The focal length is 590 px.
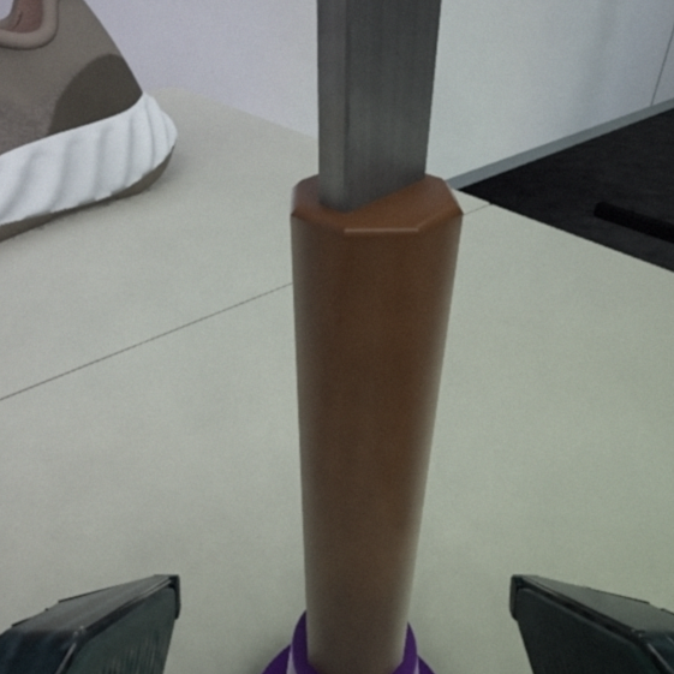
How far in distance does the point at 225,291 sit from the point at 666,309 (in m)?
0.21

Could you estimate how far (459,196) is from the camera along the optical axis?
384 millimetres

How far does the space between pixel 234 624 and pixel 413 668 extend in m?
0.07

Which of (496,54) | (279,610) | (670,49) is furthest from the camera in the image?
(670,49)

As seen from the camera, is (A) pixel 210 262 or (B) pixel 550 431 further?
(A) pixel 210 262

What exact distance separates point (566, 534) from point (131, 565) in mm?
126

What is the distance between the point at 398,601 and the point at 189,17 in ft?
2.18

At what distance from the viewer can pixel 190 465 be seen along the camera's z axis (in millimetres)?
197

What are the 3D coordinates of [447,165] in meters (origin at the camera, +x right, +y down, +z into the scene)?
(0.187, -0.291, 1.005)

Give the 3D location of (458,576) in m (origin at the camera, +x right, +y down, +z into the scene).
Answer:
(0.033, 0.066, 0.166)

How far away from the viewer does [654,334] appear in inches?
10.25

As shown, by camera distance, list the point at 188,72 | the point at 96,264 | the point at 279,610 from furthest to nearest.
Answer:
the point at 188,72 > the point at 96,264 > the point at 279,610

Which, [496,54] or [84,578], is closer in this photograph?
[84,578]

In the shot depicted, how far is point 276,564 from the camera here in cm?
16.8

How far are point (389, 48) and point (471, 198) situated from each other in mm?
350

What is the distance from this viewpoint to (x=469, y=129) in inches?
39.34

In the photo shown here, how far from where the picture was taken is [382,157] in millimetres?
53

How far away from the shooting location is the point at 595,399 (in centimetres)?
22.6

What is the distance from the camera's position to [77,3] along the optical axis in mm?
318

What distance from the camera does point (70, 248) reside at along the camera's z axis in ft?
1.06

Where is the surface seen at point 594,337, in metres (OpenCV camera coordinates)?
(0.110, 0.000, 0.258)

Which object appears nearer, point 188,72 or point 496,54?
point 188,72

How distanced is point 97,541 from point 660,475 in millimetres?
177
